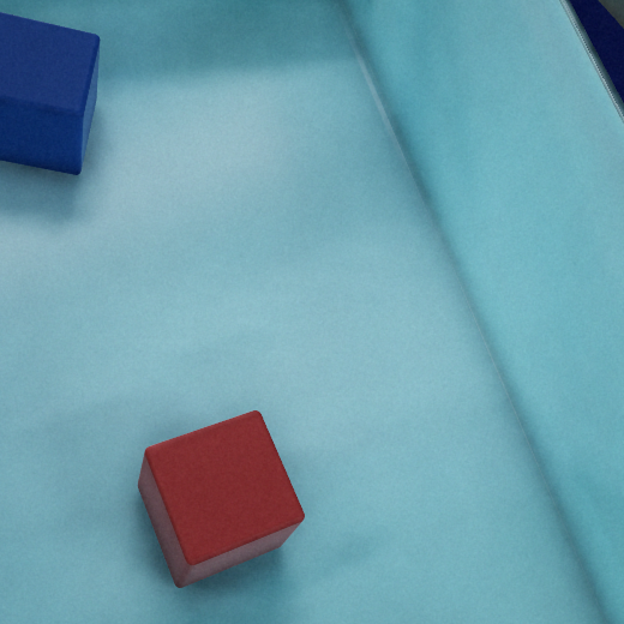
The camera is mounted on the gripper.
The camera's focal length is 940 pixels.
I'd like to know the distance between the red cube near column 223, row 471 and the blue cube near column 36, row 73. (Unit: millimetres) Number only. 138
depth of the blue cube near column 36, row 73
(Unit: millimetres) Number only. 295
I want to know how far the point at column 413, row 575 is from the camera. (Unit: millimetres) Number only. 286
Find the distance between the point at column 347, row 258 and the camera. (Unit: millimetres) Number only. 332
